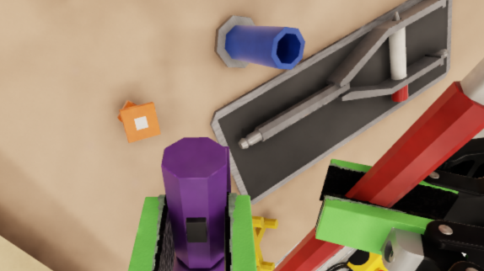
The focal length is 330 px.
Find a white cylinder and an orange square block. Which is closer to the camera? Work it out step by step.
White cylinder: pixel (399, 59), depth ≈ 39.7 cm
Orange square block: pixel (135, 122), depth ≈ 27.4 cm
Compare the depths: 27.4 < 39.7
Answer: orange square block
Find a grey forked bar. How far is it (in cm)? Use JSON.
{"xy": [343, 78], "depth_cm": 36.4}
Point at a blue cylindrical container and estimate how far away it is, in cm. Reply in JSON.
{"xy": [271, 51], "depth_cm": 24.8}
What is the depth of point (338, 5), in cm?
35.6
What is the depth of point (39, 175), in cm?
28.9
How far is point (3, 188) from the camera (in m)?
0.280
